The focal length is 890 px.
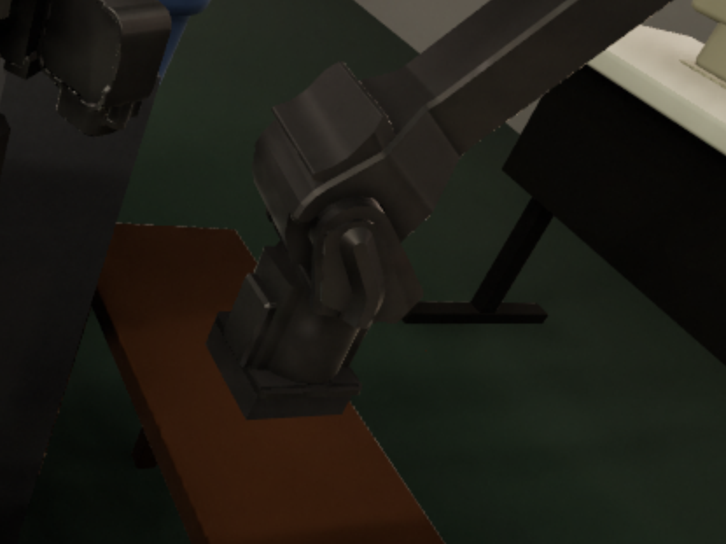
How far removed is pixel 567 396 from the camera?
2.138m

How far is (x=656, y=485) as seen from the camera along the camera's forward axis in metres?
1.988

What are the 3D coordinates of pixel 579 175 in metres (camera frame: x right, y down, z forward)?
(0.389, -0.184, 1.787)

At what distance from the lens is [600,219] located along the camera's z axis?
5.740 ft

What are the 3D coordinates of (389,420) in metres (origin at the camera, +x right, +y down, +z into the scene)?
(0.035, 0.286, 1.782)

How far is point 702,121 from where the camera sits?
150.9 centimetres

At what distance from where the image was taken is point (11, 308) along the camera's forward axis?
0.862 metres

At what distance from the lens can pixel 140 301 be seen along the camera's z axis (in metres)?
1.022

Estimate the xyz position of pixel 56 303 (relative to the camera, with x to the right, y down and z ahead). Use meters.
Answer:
(-0.320, 0.033, 0.888)

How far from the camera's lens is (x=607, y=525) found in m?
1.805

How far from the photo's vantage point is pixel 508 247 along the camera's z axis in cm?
216.6

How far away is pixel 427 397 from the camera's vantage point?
1901mm
